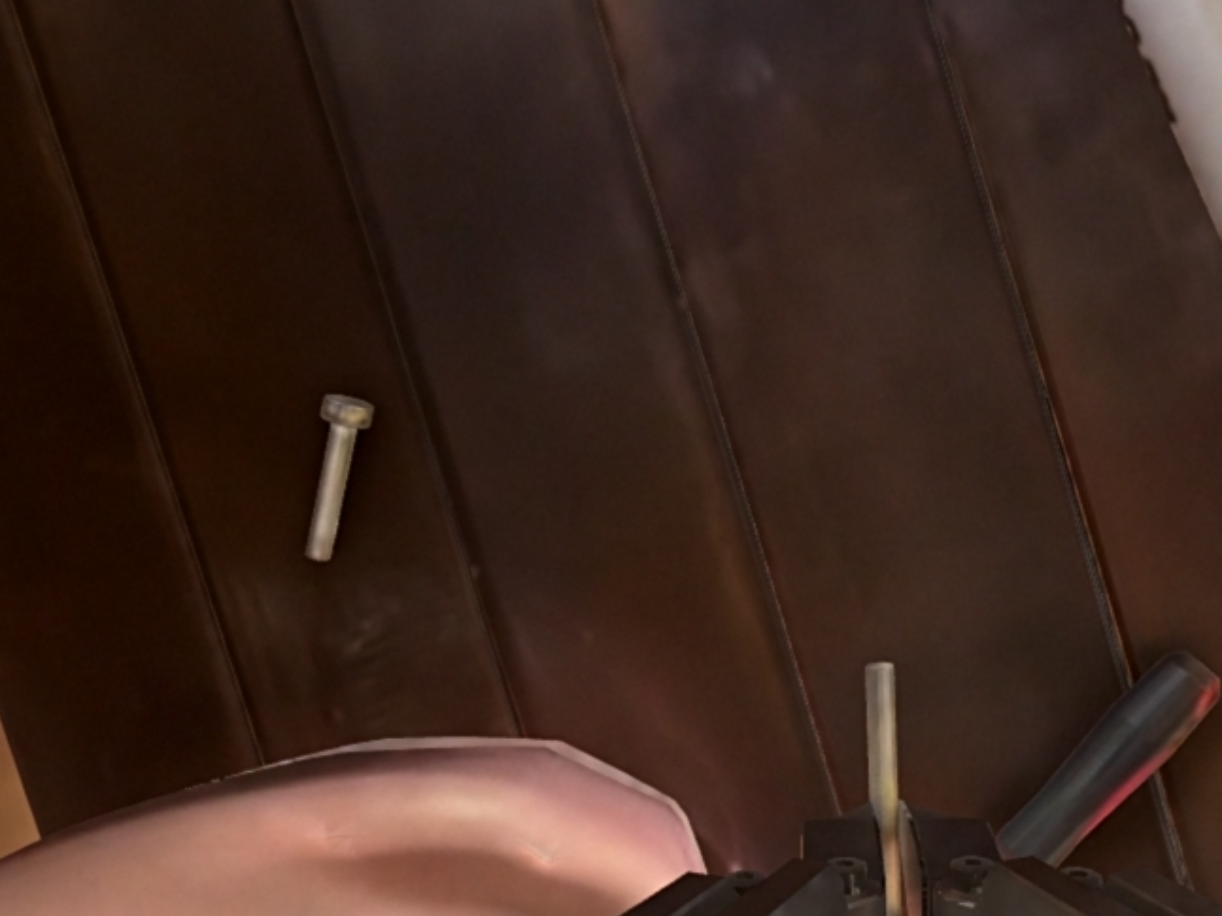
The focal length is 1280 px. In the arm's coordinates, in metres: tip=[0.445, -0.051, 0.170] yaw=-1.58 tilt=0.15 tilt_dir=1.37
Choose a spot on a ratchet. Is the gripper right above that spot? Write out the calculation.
Ratchet: at (1102, 763)
Going straight down, the gripper lands at: (920, 713)
Gap right in the picture: about 0.043 m
Gap up in the picture: about -0.008 m
Picture right, in the arm's axes = (cos(yaw), sin(yaw)) = (cos(-1.58), sin(-1.58)) = (-0.009, -1.000)
Picture up, in the arm's axes = (-sin(yaw), cos(yaw)) = (1.000, -0.009)
Move = gap right * picture right + gap up * picture up = 0.043 * (-0.009, -1.000) + (-0.008) * (1.000, -0.009) = (-0.008, -0.043) m
Goal = tip + move = (0.445, -0.051) + (-0.008, -0.043) = (0.437, -0.094) m
Distance to move = sqrt((-0.008)^2 + (-0.043)^2) = 0.044 m
Lined up (within 0.02 m)? 0.044 >= 0.02, so no
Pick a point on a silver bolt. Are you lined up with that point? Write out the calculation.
Silver bolt: at (359, 416)
Going straight down, the gripper lands at: (920, 713)
Gap right in the picture: about -0.142 m
Gap up in the picture: about 0.078 m
Picture right, in the arm's axes = (cos(yaw), sin(yaw)) = (cos(-1.58), sin(-1.58)) = (-0.009, -1.000)
Picture up, in the arm's axes = (-sin(yaw), cos(yaw)) = (1.000, -0.009)
Move = gap right * picture right + gap up * picture up = -0.142 * (-0.009, -1.000) + 0.078 * (1.000, -0.009) = (0.079, 0.141) m
Goal = tip + move = (0.445, -0.051) + (0.079, 0.141) = (0.524, 0.090) m
Distance to move = sqrt(0.079^2 + 0.141^2) = 0.162 m
Lined up (within 0.02 m)? 0.162 >= 0.02, so no
